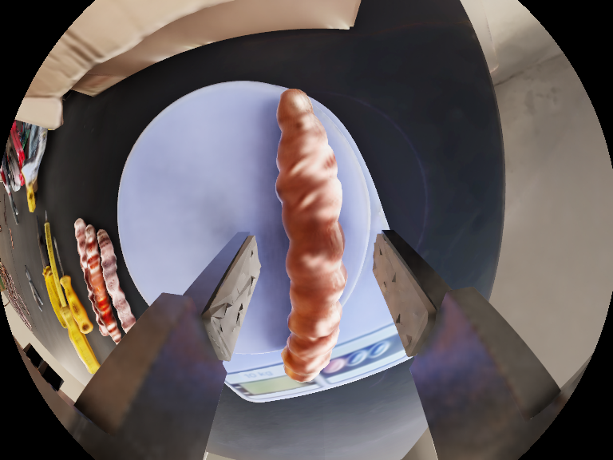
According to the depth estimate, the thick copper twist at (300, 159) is 6 centimeters from the camera.
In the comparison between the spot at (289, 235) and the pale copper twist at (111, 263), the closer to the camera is the spot at (289, 235).
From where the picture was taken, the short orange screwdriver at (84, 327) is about 14 centimeters away.
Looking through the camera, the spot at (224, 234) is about 9 centimeters away.
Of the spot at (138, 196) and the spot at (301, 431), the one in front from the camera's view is the spot at (138, 196).
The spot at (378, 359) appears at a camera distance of 12 centimeters.
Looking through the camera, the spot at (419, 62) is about 10 centimeters away.
